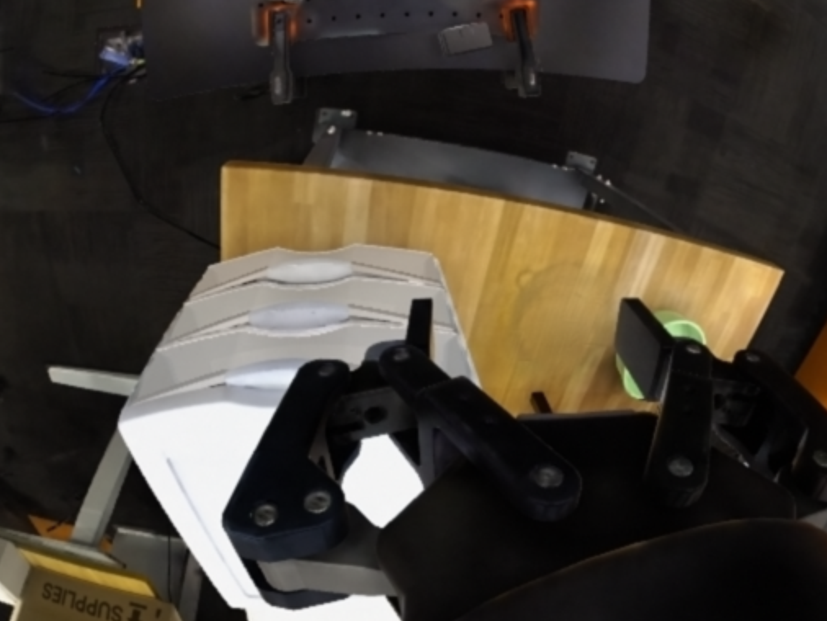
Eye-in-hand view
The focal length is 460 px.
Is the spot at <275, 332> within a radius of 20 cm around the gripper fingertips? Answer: Nope
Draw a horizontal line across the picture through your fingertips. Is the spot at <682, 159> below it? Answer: Nope
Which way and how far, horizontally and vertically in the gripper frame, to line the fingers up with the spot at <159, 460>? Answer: Left 24.3 cm, then down 14.9 cm
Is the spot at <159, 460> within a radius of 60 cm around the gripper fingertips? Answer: Yep
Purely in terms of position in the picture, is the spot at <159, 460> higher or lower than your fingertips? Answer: Lower
